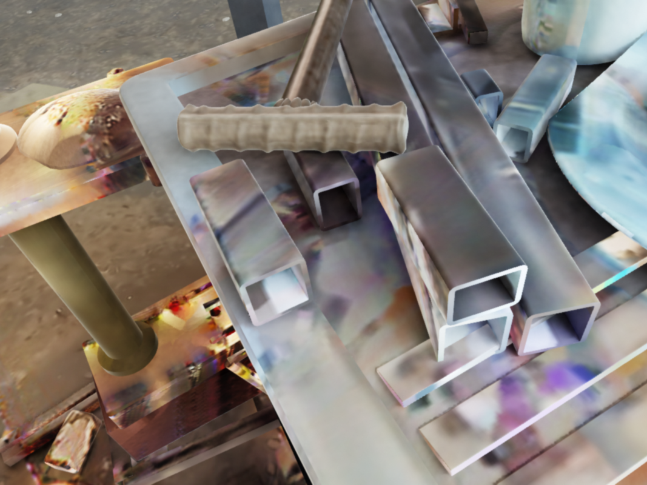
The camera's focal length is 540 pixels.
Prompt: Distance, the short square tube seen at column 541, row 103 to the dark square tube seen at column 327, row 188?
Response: ~11 cm

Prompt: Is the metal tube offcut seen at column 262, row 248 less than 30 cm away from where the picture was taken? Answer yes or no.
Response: yes

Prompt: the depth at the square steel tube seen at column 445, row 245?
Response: ~16 cm

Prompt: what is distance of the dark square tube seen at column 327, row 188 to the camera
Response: ~22 cm

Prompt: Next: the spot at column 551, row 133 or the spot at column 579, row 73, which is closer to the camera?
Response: the spot at column 551, row 133

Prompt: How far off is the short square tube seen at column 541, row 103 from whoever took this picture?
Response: ~25 cm

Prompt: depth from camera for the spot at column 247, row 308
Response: ~19 cm

